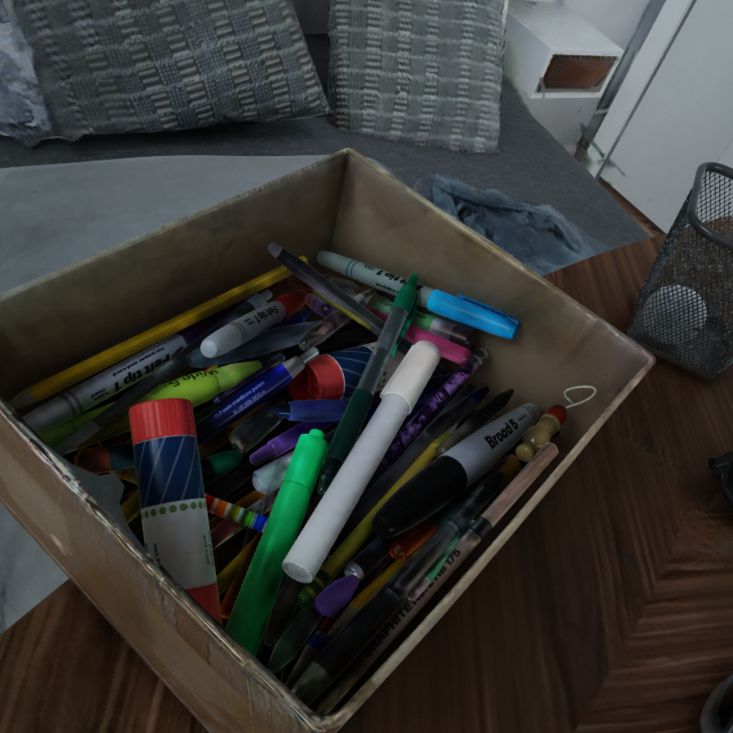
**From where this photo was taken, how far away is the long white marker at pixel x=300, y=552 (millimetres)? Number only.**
261

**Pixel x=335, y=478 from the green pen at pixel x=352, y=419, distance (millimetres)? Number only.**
35

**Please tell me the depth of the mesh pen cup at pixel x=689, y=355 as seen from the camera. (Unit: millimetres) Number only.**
467

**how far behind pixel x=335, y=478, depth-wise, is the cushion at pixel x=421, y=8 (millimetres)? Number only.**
1182

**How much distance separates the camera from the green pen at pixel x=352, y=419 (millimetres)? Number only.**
315

